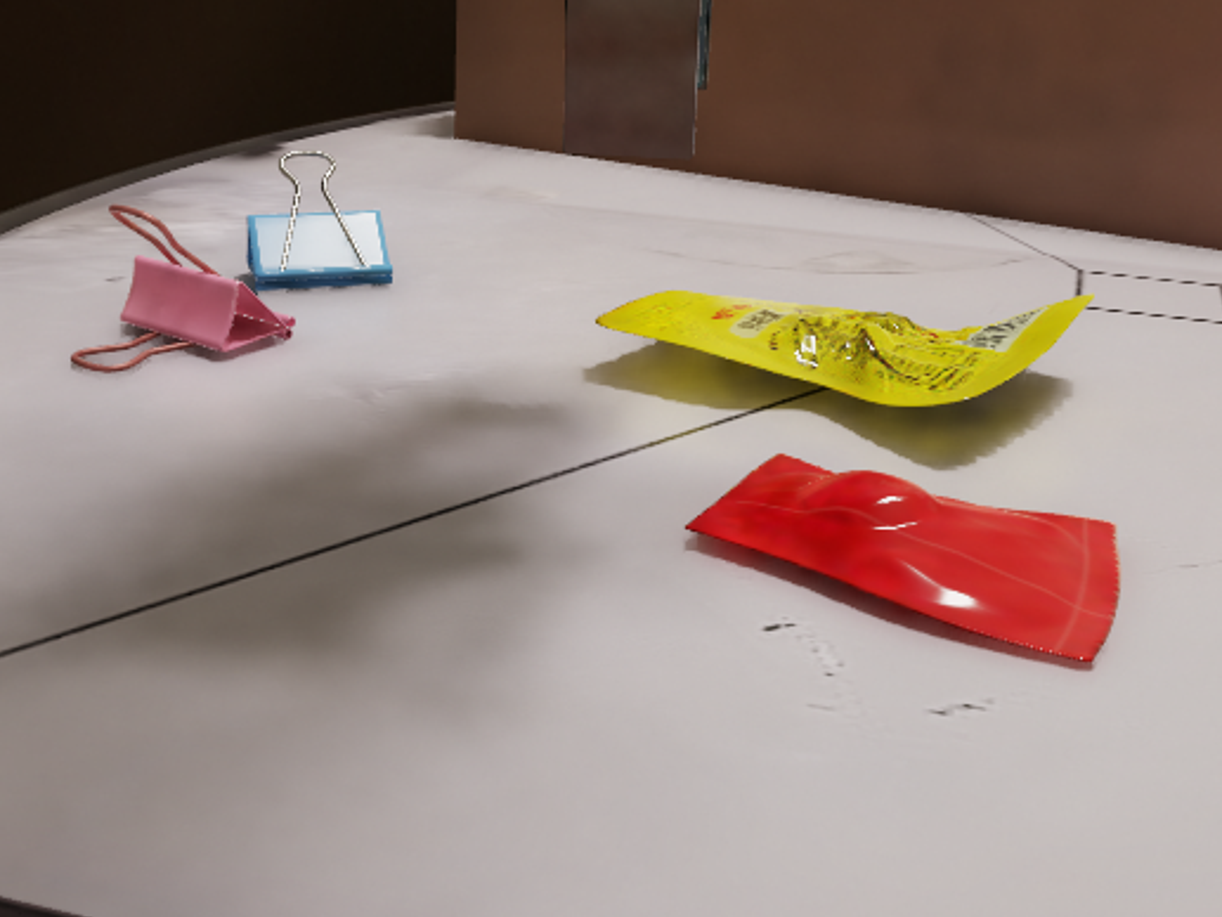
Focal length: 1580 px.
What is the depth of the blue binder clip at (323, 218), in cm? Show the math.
Physical size ≈ 4.0 cm
Edge pixels: (246, 223), (380, 215)
Size in the image = √((380 − 246)² + (223 − 215)²) = 134 px
Distance from the camera = focal length × physical size / size in the image = 1580 × 4.0 / 134 = 47.2 cm
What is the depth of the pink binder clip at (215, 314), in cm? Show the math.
Physical size ≈ 4.5 cm
Edge pixels: (128, 293), (292, 334)
Size in the image = √((292 − 128)² + (334 − 293)²) = 169 px
Distance from the camera = focal length × physical size / size in the image = 1580 × 4.5 / 169 = 42.1 cm
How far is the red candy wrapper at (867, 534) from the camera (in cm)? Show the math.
Physical size ≈ 7.8 cm
Edge pixels: (720, 498), (1119, 597)
Size in the image = √((1119 − 720)² + (597 − 498)²) = 411 px
Distance from the camera = focal length × physical size / size in the image = 1580 × 7.8 / 411 = 30.0 cm
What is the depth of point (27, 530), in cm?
30.4
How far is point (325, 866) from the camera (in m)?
0.21
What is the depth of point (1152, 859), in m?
0.22
